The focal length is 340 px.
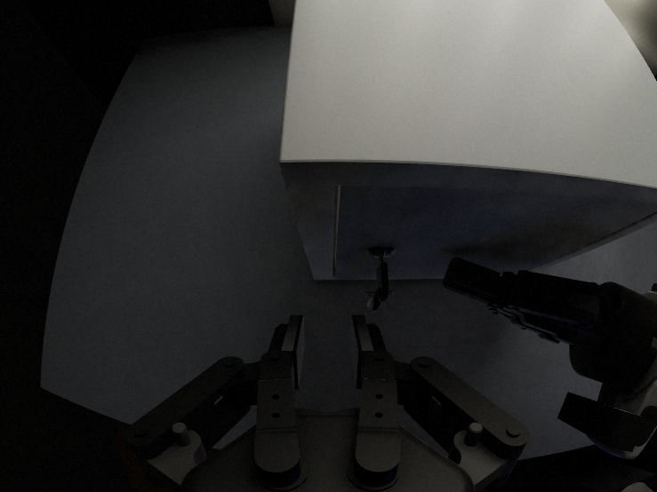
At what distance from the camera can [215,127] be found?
407 millimetres

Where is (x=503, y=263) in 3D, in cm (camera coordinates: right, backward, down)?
(15.9, -27.6, 1.6)

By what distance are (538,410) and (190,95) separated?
61.8 cm

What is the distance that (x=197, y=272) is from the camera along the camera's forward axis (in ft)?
1.172

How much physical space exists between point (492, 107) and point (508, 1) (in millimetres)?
100

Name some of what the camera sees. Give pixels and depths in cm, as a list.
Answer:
- dark keys (380, 289): 22.6 cm

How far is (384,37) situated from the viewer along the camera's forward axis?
13.0 cm

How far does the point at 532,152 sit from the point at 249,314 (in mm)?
305

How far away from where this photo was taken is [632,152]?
4.57 inches

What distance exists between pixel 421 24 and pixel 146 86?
1.541 ft

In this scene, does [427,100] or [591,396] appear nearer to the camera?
[427,100]

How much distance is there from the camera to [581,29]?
14.1 centimetres

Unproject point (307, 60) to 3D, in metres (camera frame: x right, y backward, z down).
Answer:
(-0.009, -0.126, -0.077)

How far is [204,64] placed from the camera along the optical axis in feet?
1.444

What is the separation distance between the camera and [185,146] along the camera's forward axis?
400mm

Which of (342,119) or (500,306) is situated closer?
(342,119)

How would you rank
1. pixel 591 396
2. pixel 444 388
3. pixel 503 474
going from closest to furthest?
pixel 503 474
pixel 444 388
pixel 591 396

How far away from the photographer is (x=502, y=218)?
16.6cm
